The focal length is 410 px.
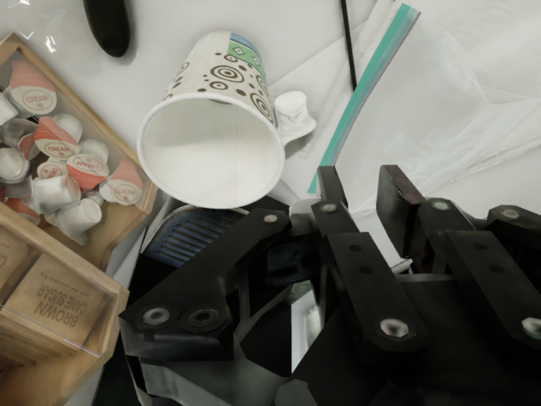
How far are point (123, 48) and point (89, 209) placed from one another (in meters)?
0.153

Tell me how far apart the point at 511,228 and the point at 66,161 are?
1.164ft

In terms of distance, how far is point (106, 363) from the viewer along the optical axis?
35.6cm

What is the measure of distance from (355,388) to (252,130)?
0.256 meters

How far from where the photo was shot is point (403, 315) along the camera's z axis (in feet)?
0.244

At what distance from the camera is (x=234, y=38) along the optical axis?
0.294 metres

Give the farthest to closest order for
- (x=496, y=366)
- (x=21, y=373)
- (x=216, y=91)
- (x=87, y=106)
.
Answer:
(x=87, y=106)
(x=21, y=373)
(x=216, y=91)
(x=496, y=366)

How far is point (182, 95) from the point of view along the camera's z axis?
0.215 metres

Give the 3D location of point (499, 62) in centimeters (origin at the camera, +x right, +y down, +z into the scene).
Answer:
(17.7, -10.9, 31.4)

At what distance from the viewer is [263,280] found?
4.87 inches

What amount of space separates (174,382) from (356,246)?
5.0 cm

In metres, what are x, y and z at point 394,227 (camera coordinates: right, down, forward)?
(0.044, 0.009, 0.146)

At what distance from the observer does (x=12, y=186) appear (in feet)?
1.221

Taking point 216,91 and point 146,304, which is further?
point 216,91

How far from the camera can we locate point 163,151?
272 mm

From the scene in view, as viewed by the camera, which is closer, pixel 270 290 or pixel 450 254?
pixel 450 254

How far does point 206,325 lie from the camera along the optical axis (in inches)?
3.11
